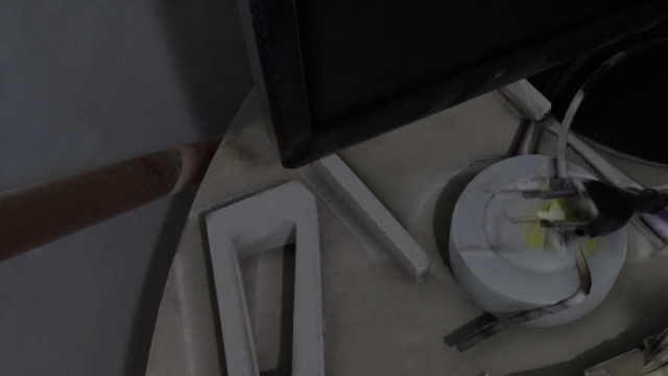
Measured point to point, the spot at pixel (505, 183) and the large white bracket near (279, 205) are 108 millimeters apart.
The depth at the brown wooden strip near (86, 196) is 380 millimeters.
The range from the camera to the large white bracket near (279, 205) is 417 millimeters.
The distance from the camera to the black power plug near (599, 204) is 380 millimeters.
The spot at pixel (625, 80) sits 466 millimeters from the camera.
In this photo, of the spot at pixel (51, 238) and the spot at pixel (505, 183), the one closer to the camera is the spot at pixel (51, 238).
From the look of it, the spot at pixel (287, 24) is 286 millimeters from the camera.
The distance from the camera to the spot at pixel (289, 124) comes out to 335 millimeters.
